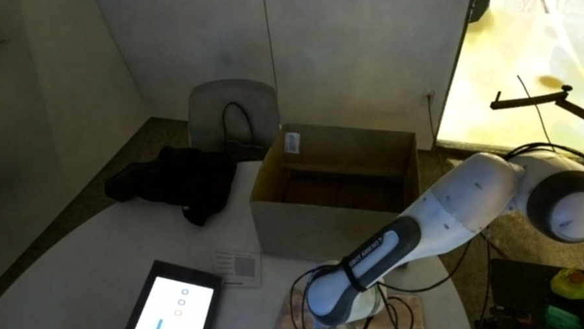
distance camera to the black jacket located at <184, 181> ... 110 cm
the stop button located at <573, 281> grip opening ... 9 cm
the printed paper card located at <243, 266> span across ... 14 cm
